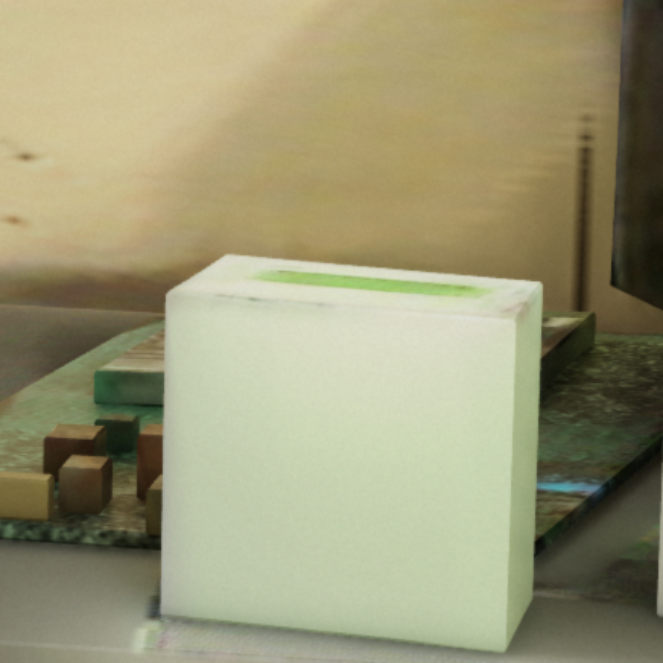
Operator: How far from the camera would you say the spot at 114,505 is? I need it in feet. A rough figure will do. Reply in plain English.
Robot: 7 feet or so.
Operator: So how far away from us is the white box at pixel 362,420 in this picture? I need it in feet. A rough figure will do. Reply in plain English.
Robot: Roughly 7 feet.
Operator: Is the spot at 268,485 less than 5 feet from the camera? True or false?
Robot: false
